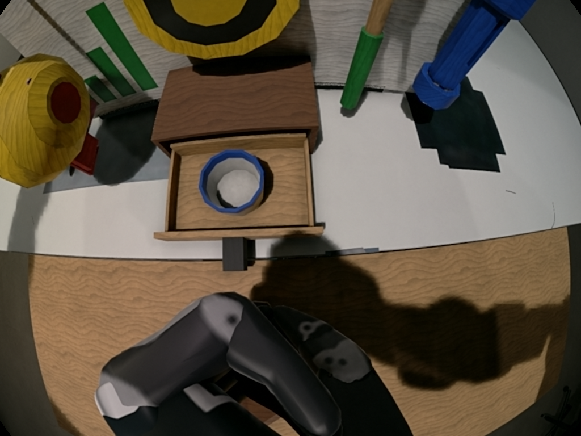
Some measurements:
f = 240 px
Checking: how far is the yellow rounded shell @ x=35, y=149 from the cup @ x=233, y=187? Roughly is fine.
Approx. 16 cm.
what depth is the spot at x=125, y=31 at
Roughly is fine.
Approx. 12 cm.
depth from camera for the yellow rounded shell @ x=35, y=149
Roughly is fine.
Approx. 9 cm.
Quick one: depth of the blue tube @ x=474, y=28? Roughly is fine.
Approx. 9 cm.
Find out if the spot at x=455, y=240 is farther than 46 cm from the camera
No.
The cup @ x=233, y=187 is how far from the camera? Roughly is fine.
Approx. 20 cm.
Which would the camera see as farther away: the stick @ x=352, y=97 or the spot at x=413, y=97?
The spot at x=413, y=97.
